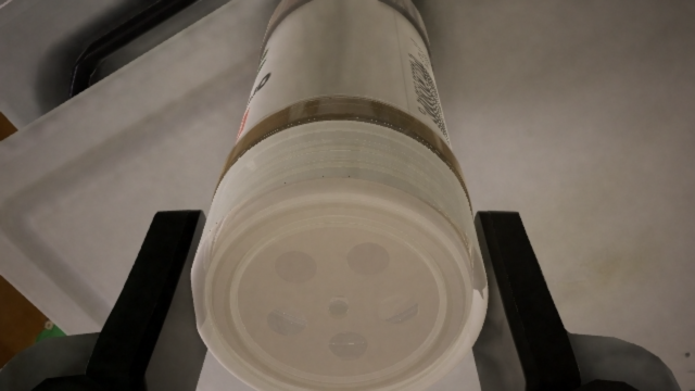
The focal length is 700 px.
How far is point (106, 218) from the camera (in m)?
0.222
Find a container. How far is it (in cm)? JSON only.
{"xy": [314, 294], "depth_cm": 10.0}
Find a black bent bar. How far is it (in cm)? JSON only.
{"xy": [85, 63], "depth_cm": 23.7}
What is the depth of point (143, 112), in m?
0.203
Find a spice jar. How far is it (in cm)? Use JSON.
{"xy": [349, 38], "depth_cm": 13.8}
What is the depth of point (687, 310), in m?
0.248
